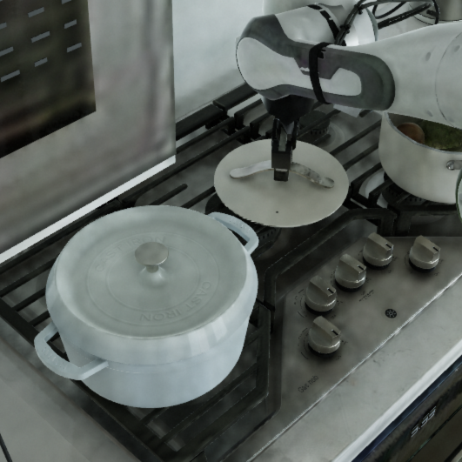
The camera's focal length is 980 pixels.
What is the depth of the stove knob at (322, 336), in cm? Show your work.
Real size ≈ 4.3 cm
Endpoints: (310, 328), (338, 347)
Apparent size = √((338 - 310)² + (347 - 328)²) = 34 px
Depth = focal length × real size / apparent size = 980 × 4.3 / 34 = 123.9 cm
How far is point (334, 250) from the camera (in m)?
1.456
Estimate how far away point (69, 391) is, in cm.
119.6
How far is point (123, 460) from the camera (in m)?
1.134
